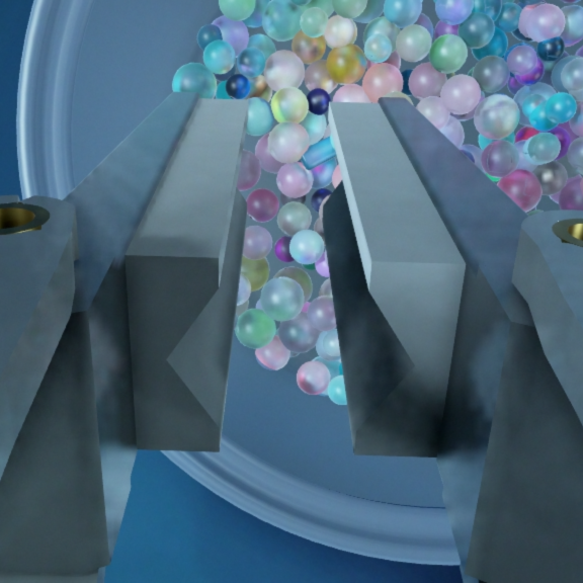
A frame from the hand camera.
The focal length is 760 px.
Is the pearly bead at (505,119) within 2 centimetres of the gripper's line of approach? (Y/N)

N

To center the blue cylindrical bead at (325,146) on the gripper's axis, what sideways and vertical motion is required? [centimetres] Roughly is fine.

1 centimetre to the right, 1 centimetre down

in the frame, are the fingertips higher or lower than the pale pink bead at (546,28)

lower

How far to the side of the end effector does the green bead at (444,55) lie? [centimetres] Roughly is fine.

3 centimetres to the right

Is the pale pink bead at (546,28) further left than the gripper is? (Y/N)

N

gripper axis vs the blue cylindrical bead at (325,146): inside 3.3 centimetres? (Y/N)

Y

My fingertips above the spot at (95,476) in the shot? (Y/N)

Y

